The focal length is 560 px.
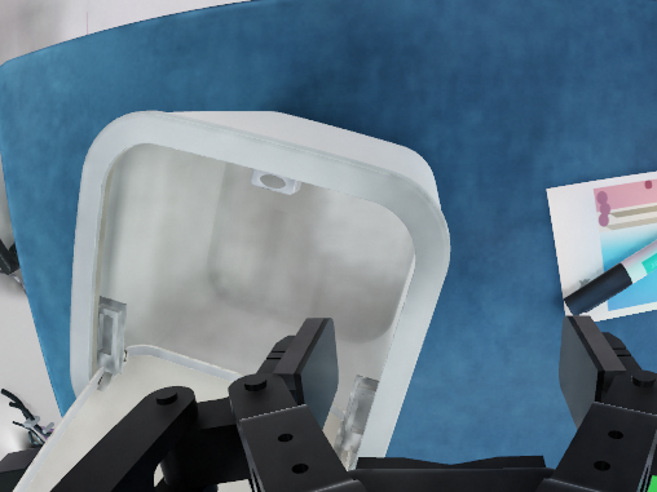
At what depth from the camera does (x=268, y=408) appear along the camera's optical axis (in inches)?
4.09

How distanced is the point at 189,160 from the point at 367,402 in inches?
6.29

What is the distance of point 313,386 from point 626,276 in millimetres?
260

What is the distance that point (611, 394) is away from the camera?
94 millimetres

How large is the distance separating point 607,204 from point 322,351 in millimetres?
255

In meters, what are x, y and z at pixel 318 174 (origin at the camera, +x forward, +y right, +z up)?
(0.183, -0.003, 0.023)

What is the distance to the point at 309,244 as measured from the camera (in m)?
0.363

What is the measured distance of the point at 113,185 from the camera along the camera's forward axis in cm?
22.2

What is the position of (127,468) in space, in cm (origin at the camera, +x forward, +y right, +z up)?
(8.8, -3.6, -3.6)

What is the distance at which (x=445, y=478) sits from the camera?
7.9cm

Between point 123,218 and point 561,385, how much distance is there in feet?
0.624

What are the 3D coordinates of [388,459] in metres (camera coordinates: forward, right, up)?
(0.087, 0.009, -0.035)

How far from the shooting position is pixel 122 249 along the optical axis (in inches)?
9.68

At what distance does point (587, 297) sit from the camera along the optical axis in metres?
0.320

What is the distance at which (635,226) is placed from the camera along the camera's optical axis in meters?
0.319

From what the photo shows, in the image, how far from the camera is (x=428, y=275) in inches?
7.24
